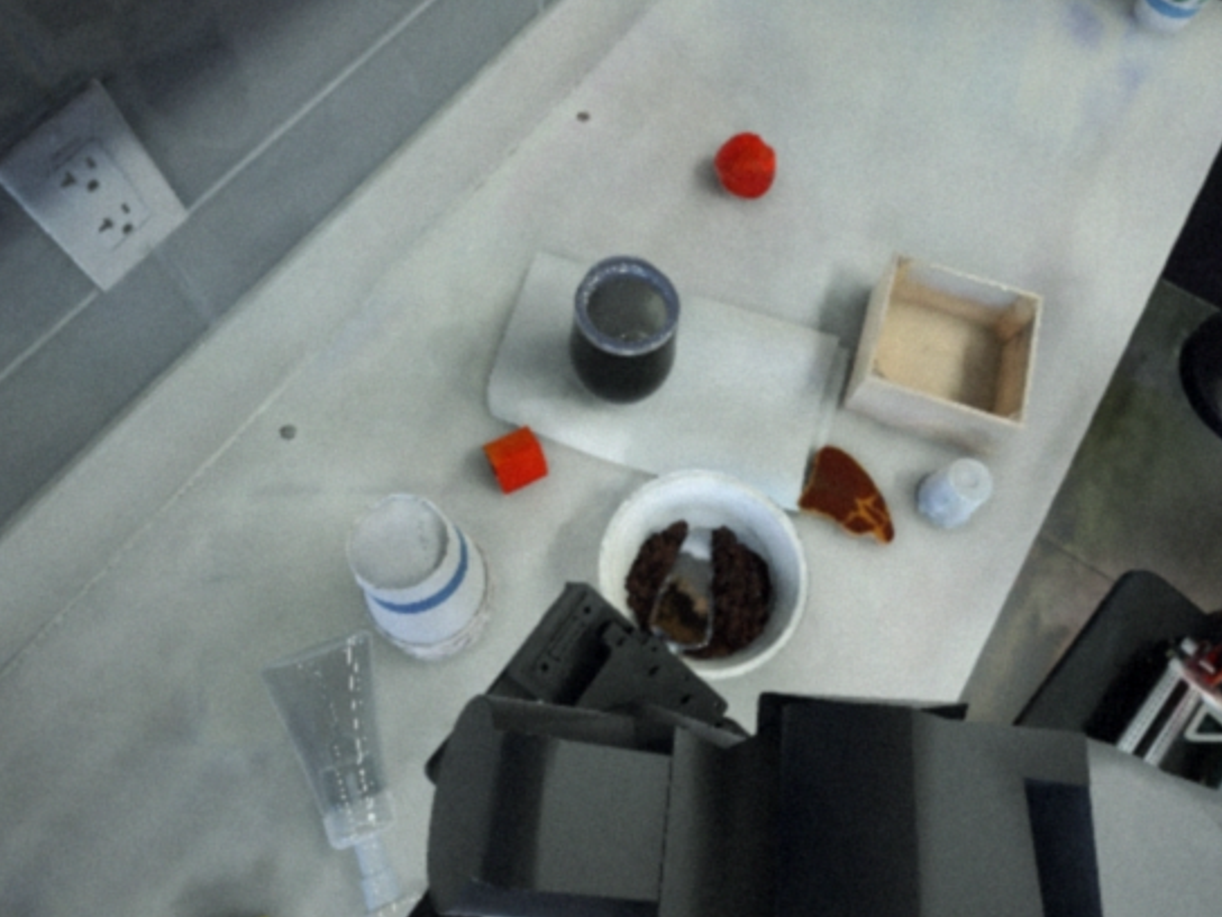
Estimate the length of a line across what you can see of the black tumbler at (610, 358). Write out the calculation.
Physical size ≈ 8.4 cm
Endpoints: (568, 354), (672, 366)
Size in pixels = √((672 − 568)² + (366 − 354)²) = 105 px
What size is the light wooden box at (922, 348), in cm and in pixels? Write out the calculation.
Physical size ≈ 14.3 cm
Endpoints: (862, 330), (1030, 381)
Size in pixels = √((1030 − 862)² + (381 − 330)²) = 176 px
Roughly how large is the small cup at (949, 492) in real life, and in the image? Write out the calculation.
Physical size ≈ 6.4 cm
Endpoints: (925, 517), (980, 463)
Size in pixels = √((980 − 925)² + (517 − 463)²) = 77 px
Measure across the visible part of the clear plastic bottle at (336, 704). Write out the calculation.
Physical size ≈ 11.1 cm
Endpoints: (310, 643), (375, 795)
Size in pixels = √((375 − 310)² + (795 − 643)²) = 165 px
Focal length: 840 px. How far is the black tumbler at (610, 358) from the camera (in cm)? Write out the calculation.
Distance = focal length × physical size / size in pixels = 840 × 8.4 / 105 = 67.2 cm
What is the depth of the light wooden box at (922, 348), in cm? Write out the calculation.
Distance = focal length × physical size / size in pixels = 840 × 14.3 / 176 = 68.2 cm
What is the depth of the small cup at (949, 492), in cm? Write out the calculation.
Distance = focal length × physical size / size in pixels = 840 × 6.4 / 77 = 69.8 cm
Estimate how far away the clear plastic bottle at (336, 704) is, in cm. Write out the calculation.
Distance = focal length × physical size / size in pixels = 840 × 11.1 / 165 = 56.5 cm
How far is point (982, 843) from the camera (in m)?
0.191
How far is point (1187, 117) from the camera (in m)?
0.911
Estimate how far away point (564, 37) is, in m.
0.814
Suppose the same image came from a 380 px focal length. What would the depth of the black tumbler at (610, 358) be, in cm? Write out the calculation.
Distance = focal length × physical size / size in pixels = 380 × 8.4 / 105 = 30.4 cm
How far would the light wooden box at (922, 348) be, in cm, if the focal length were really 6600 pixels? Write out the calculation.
Distance = focal length × physical size / size in pixels = 6600 × 14.3 / 176 = 536.2 cm
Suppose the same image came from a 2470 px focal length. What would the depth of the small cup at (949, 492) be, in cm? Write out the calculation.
Distance = focal length × physical size / size in pixels = 2470 × 6.4 / 77 = 205.3 cm
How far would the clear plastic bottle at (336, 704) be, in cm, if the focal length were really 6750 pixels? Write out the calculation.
Distance = focal length × physical size / size in pixels = 6750 × 11.1 / 165 = 454.1 cm
